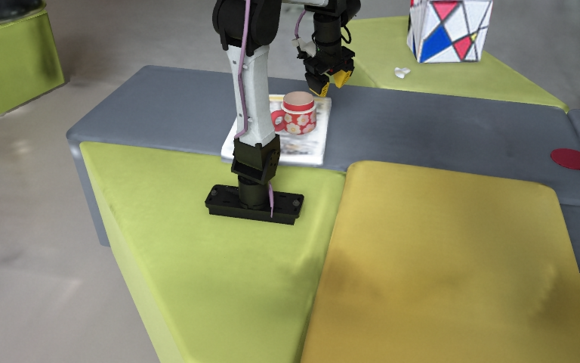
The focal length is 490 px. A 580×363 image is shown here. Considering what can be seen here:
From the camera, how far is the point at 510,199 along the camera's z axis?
983 millimetres

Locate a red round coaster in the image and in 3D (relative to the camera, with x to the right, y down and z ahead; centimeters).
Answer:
[571, 156], at (67.9, -5.9, 118.0)

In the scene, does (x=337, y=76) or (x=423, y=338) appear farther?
(x=337, y=76)

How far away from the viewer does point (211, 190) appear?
1040mm

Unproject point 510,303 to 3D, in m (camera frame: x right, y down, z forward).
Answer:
(0.348, 0.192, 0.769)

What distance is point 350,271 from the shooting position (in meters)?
0.828

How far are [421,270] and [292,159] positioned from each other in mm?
450

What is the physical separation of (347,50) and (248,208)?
16.88 inches

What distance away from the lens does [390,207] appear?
3.166 ft

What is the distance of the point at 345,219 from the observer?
3.080 feet

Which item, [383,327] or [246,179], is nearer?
[383,327]

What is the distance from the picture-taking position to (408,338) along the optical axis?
0.718 m

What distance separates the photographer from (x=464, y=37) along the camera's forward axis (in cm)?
159.2

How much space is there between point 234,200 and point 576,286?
24.98 inches

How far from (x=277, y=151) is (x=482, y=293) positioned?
1.450ft

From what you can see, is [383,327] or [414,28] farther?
[414,28]

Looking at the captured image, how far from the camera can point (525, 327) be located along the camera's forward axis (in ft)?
2.404

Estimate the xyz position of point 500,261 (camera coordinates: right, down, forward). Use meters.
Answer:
(0.363, 0.138, 0.844)
